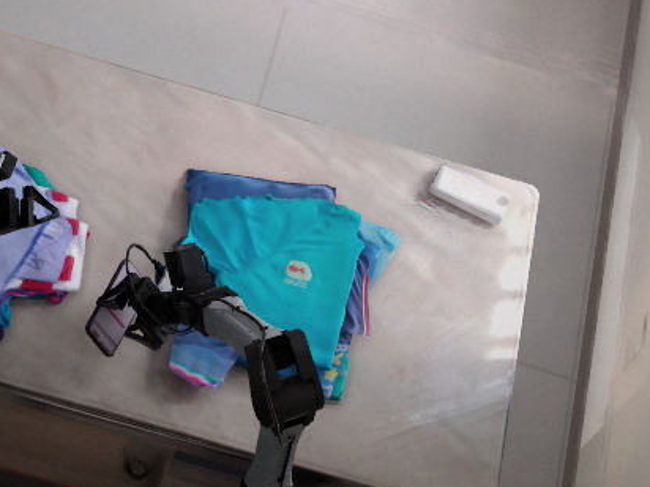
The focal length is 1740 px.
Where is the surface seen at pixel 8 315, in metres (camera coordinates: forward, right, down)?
(2.948, -0.538, 0.124)

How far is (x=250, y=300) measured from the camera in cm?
304.9

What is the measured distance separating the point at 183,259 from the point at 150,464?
0.531 meters

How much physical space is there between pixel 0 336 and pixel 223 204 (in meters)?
0.475

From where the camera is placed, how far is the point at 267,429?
102.88 inches

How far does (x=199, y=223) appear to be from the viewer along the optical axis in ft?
10.187

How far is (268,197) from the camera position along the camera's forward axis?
3.160 meters

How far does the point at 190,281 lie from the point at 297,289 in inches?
13.23

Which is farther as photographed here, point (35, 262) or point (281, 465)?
point (35, 262)

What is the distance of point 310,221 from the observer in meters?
3.155

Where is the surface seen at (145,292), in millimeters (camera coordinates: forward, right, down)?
(2871, -295, 81)

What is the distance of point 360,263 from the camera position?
315.4 cm

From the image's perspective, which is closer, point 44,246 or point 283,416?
point 283,416

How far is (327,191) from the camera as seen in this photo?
10.614ft

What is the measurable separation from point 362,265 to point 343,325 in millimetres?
130

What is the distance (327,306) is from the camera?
3079 millimetres

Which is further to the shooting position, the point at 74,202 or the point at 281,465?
the point at 74,202
